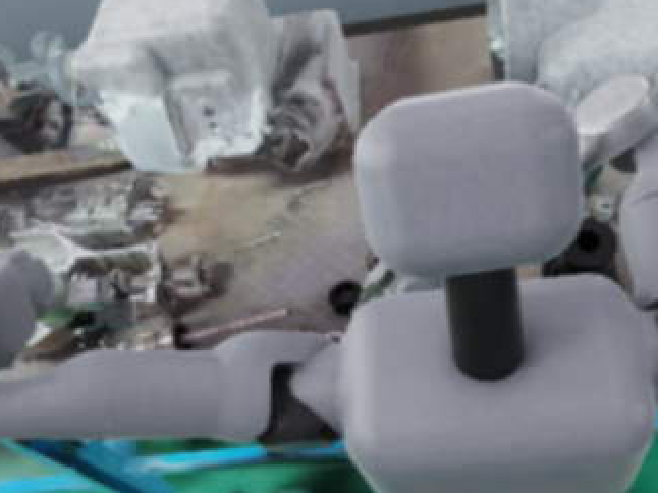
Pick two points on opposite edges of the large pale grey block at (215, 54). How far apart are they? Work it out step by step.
Actual size ≈ 60.2 cm
Opposite edges: (48, 60), (348, 51)
Apparent size = √((348 - 48)² + (60 - 51)²) = 300 px
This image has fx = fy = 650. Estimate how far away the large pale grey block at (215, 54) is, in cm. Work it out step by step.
Depth = focal length × actual size / apparent size = 650 × 60.2 / 300 = 130.4 cm
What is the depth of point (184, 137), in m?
1.275
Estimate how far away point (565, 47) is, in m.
1.238
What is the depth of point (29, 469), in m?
2.003
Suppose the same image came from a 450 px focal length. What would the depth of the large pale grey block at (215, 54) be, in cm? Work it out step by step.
Depth = focal length × actual size / apparent size = 450 × 60.2 / 300 = 90.3 cm
